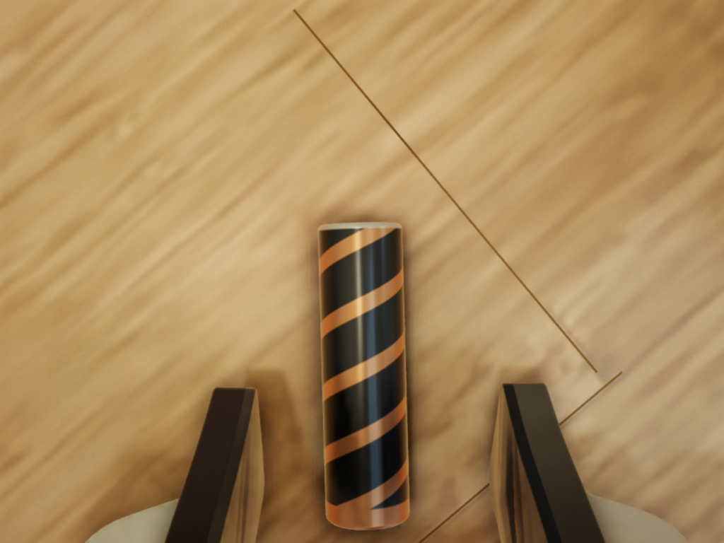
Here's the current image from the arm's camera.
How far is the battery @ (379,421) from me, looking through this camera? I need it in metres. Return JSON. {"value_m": 0.120}
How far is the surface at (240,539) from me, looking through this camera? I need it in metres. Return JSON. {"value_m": 0.103}
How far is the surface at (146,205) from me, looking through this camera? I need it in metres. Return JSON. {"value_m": 0.134}
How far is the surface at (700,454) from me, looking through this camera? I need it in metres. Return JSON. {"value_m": 0.135}
